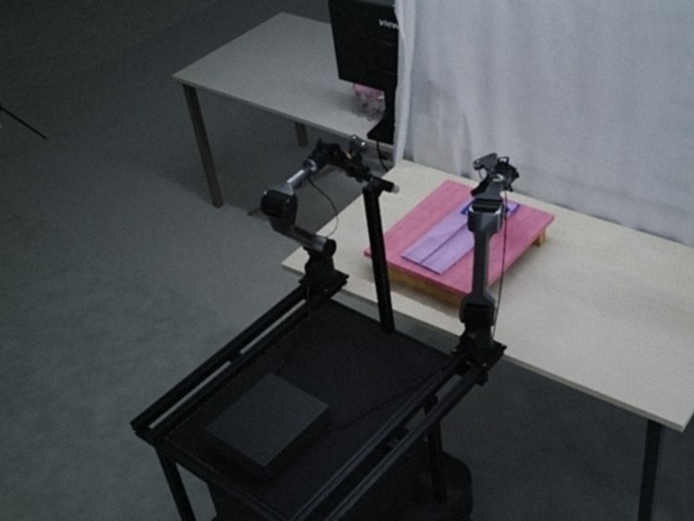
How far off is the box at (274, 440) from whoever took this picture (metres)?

around 2.55 m

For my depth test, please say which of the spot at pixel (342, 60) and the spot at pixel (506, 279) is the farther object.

the spot at pixel (342, 60)

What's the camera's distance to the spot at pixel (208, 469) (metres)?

around 2.60 m

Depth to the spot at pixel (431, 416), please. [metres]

around 2.61 m

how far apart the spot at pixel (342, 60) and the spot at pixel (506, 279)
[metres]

around 1.25 m

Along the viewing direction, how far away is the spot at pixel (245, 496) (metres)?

around 2.51 m

